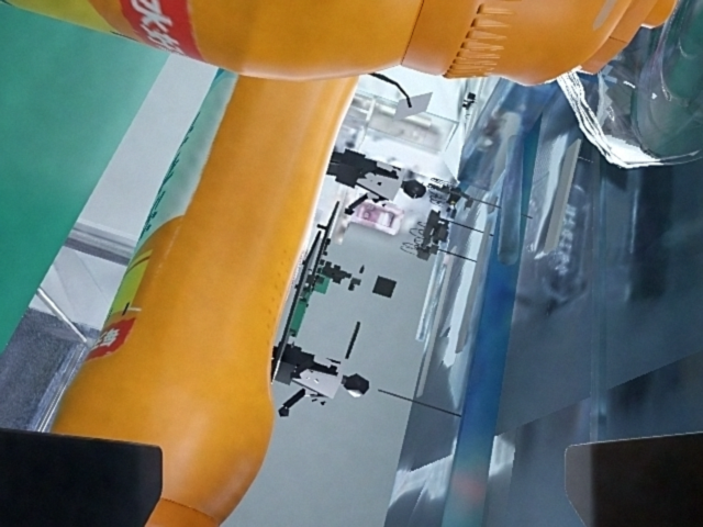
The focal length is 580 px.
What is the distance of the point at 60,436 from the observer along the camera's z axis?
87 millimetres

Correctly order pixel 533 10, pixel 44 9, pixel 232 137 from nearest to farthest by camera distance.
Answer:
1. pixel 533 10
2. pixel 44 9
3. pixel 232 137

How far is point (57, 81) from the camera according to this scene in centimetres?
43.8

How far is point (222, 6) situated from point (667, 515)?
10.2 cm

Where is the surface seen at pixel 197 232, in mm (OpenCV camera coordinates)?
(-54, -11, 204)

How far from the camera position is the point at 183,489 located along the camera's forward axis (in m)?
0.172

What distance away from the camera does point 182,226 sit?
0.672 feet

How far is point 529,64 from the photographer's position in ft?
0.306

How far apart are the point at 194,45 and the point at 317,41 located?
23mm

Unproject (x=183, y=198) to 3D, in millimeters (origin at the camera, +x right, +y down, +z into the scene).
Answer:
(-61, -24, 213)

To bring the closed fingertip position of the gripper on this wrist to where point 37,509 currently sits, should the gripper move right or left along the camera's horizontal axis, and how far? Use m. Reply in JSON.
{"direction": "left", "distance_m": 0.047}

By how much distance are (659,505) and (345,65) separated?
0.085m

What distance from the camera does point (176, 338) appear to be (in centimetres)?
18.0

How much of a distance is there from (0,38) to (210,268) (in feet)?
0.904

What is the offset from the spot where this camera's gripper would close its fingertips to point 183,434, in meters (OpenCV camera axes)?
(-0.052, 0.007, 0.046)

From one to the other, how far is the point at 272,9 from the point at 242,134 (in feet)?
0.492

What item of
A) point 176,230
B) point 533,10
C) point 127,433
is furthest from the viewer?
point 176,230

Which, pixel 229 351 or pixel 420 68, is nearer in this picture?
pixel 420 68

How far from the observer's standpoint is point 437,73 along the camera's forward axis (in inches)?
3.94

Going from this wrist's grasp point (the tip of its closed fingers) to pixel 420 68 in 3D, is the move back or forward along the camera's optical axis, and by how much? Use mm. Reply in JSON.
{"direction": "back", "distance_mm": 25}

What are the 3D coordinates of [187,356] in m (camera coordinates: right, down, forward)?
(-0.050, 0.028, 0.178)

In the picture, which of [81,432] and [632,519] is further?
[81,432]

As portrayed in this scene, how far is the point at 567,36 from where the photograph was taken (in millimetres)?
86

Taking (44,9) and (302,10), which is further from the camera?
(44,9)

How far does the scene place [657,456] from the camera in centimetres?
9.1

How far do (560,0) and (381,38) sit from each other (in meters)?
0.026

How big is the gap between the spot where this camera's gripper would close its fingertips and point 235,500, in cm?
8.2
